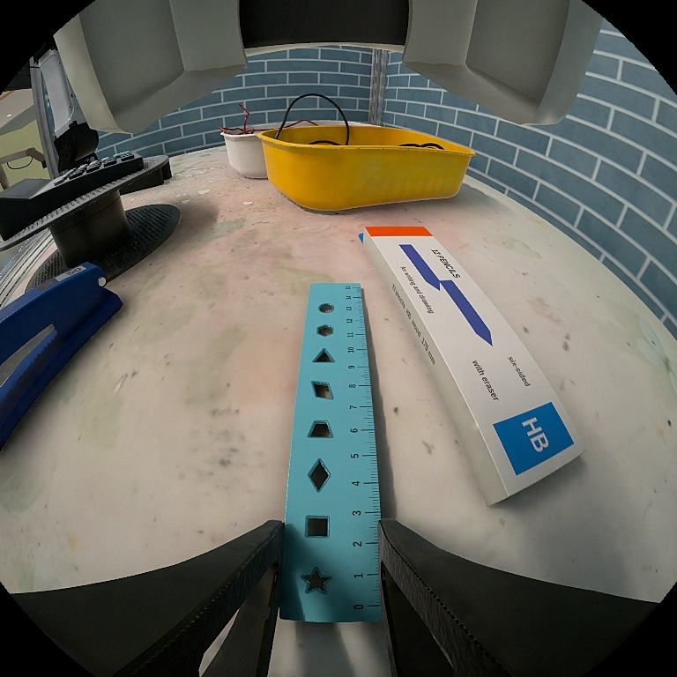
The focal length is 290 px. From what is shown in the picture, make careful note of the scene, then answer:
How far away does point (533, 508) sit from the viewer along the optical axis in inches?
3.19

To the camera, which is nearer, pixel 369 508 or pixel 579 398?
pixel 369 508

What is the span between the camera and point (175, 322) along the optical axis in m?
0.144

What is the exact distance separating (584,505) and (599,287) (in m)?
0.235

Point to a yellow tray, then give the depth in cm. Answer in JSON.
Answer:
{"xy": [390, 182], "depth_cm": 24.1}

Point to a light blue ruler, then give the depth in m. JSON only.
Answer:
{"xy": [347, 420], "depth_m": 0.101}

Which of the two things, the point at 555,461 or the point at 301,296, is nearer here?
the point at 555,461

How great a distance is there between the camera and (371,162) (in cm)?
21.5

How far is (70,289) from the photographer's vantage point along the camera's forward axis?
113 mm

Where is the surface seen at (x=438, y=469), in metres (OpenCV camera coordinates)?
(0.038, 0.049, 0.096)

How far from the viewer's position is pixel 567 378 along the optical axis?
0.411ft

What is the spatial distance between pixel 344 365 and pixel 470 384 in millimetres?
52

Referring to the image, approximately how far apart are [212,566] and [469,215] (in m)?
0.341

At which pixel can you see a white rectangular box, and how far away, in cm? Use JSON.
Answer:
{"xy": [509, 433], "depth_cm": 8.8}

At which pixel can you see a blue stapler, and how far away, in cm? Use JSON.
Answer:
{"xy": [35, 340], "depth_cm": 9.8}

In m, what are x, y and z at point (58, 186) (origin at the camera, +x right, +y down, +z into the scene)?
(-0.216, -0.117, 0.122)

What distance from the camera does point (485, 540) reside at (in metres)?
0.075

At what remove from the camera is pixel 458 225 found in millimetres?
251

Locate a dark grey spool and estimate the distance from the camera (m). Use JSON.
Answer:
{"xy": [107, 235], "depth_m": 0.193}

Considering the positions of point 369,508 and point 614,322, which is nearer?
point 369,508

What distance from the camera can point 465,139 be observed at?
451mm

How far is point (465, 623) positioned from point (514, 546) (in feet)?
0.280
